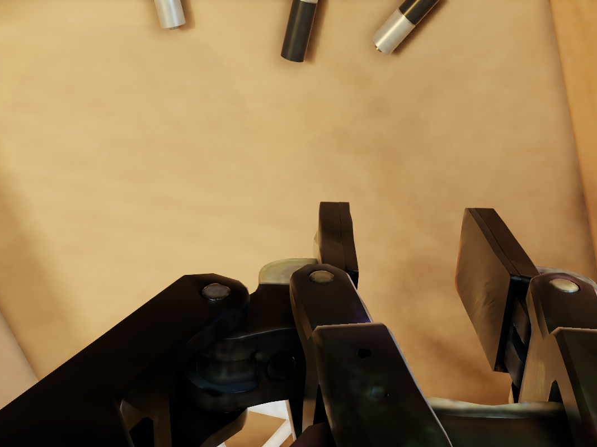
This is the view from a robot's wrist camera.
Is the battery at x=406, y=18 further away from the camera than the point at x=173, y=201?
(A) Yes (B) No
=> B
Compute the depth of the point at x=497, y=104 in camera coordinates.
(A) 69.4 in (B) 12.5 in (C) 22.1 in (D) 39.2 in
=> B
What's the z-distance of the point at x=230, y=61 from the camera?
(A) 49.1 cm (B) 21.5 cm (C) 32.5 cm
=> C
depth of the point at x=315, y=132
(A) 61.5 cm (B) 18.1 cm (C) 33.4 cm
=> C
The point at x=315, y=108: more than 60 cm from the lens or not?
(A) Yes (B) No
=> B
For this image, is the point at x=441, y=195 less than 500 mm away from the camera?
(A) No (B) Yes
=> B
